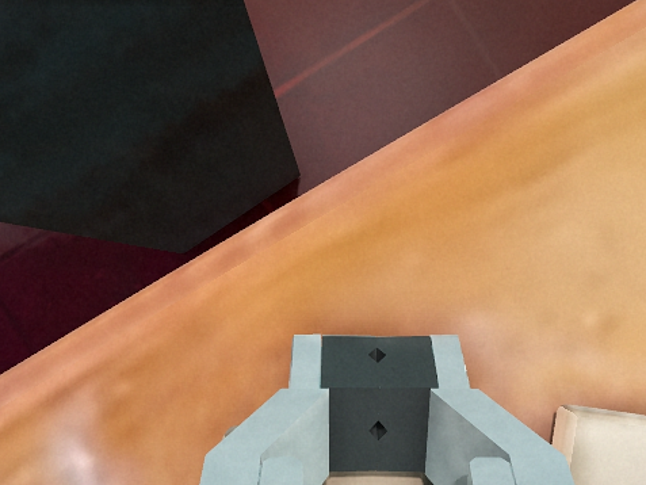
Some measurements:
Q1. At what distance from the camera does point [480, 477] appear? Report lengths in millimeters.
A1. 118

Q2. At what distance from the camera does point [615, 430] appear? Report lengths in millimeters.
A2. 151

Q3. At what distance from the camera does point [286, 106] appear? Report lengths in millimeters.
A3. 868

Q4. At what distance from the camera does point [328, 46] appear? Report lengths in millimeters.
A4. 870

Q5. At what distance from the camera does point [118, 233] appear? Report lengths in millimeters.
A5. 577

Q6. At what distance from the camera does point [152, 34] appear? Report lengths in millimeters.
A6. 301

